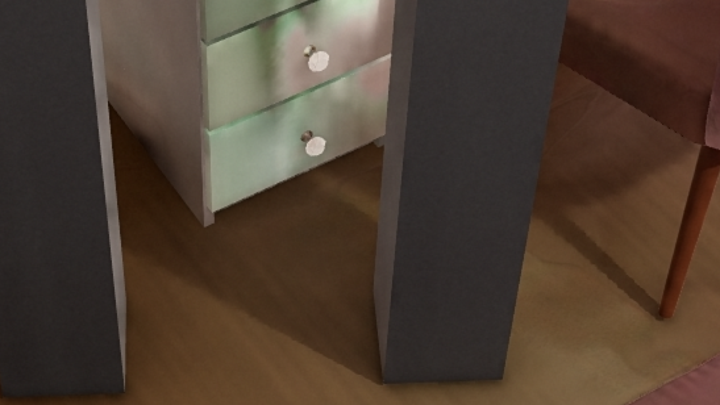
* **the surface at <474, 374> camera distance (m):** 2.05
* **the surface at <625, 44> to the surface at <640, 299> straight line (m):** 0.43
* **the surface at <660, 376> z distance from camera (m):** 2.09
